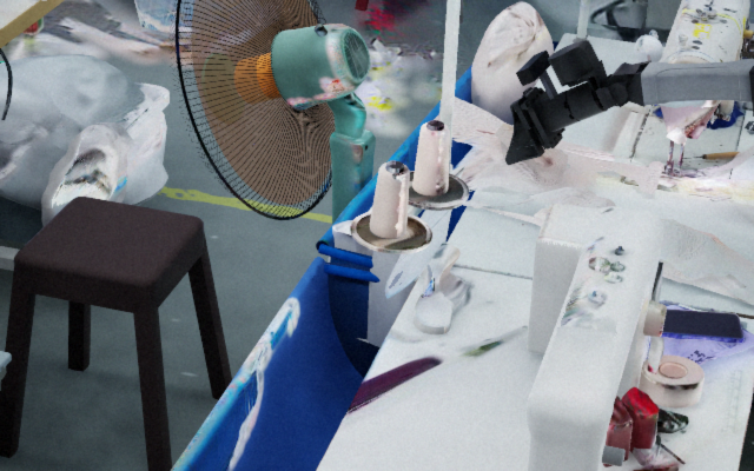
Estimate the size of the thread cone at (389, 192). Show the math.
Physical span ≈ 10.9 cm
Endpoints: (387, 238), (392, 160)
Span in pixels = √((392 - 387)² + (238 - 160)²) = 78 px
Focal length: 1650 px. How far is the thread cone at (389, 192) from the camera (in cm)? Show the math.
Depth = focal length × physical span / span in pixels = 1650 × 10.9 / 78 = 230.6 cm
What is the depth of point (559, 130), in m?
2.805
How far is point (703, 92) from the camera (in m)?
2.629
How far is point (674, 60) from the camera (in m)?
2.805
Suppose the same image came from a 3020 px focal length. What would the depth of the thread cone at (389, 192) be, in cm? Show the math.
Depth = focal length × physical span / span in pixels = 3020 × 10.9 / 78 = 422.0 cm
